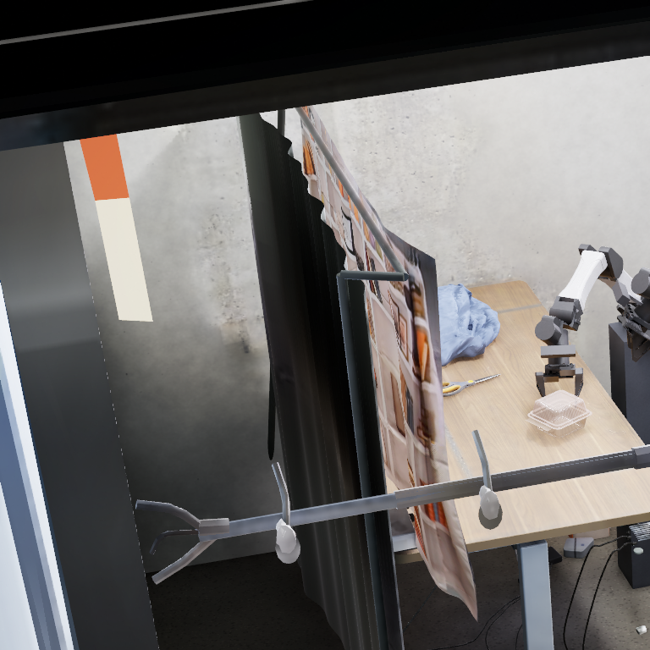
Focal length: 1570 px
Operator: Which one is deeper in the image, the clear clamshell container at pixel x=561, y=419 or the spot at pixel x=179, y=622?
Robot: the spot at pixel x=179, y=622
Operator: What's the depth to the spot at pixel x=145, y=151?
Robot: 4.77 m
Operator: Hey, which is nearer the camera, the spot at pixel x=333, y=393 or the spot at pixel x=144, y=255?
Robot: the spot at pixel x=333, y=393
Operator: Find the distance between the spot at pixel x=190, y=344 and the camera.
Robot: 5.03 m
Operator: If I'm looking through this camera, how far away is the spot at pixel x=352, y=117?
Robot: 4.81 m
